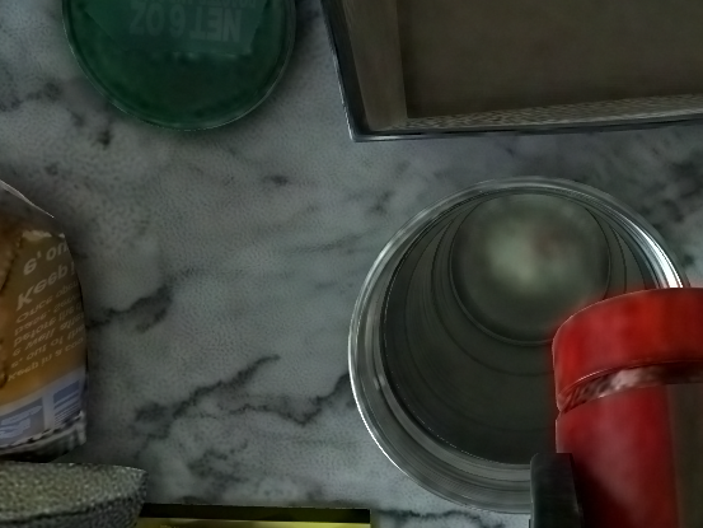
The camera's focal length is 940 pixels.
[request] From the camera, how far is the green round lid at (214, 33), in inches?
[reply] 14.7 in
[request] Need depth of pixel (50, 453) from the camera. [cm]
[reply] 40.2 cm
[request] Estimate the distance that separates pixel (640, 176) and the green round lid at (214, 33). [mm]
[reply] 172 mm
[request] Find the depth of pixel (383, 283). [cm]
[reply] 27.2 cm
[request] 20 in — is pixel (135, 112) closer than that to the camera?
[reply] yes
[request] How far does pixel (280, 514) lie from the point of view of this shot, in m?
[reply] 0.414 m
